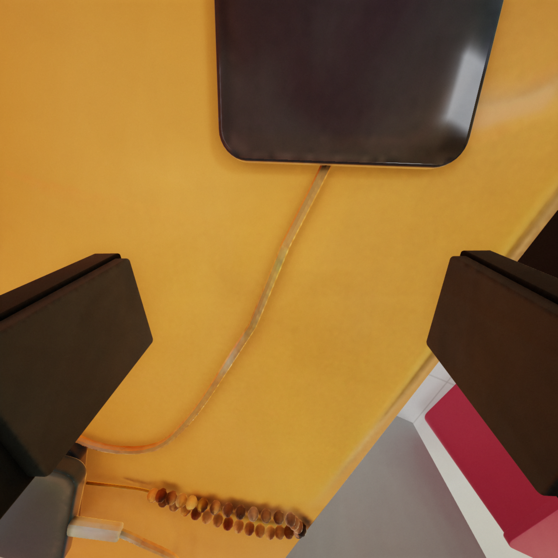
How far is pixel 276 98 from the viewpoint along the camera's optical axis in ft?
0.247

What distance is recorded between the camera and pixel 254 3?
0.225 ft

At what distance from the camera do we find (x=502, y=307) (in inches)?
1.77

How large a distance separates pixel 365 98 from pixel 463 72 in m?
0.028

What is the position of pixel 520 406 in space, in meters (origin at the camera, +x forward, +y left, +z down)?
(0.041, -0.040, 0.021)

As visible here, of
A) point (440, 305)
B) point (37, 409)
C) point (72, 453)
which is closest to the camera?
point (37, 409)

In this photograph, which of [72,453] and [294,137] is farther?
[72,453]

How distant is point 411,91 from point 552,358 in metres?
0.077

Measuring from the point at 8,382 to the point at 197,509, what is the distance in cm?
15.9

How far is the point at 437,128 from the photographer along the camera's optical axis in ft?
0.249

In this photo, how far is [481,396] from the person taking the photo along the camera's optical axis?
0.050m

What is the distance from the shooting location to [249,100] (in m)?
0.076

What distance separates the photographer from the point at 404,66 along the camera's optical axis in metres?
0.072

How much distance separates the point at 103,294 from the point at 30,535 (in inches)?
7.03

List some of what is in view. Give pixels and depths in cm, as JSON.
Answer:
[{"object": "beaded strap", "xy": [296, 530], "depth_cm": 14.6}]

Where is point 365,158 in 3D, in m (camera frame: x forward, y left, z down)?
(0.079, -0.028, -0.039)

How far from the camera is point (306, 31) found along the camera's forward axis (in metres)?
0.070

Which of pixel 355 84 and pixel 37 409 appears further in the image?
pixel 355 84
